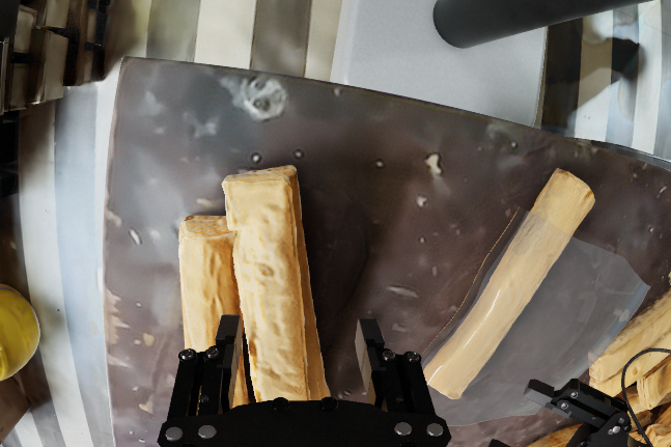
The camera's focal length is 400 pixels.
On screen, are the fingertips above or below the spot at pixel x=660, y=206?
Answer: below
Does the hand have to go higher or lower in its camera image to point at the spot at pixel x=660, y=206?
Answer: up
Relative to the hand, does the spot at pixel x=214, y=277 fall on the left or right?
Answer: left
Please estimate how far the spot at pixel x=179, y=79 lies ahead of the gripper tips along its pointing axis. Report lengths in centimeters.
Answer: 10.1
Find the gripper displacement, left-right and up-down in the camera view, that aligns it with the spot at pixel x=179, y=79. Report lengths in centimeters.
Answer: left 7.1 and up 10.5
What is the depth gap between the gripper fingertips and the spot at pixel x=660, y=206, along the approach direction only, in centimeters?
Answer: 9.0
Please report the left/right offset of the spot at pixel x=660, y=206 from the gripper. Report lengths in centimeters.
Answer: right 33.0
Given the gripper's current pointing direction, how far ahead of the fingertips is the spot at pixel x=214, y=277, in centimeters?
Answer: 4.3
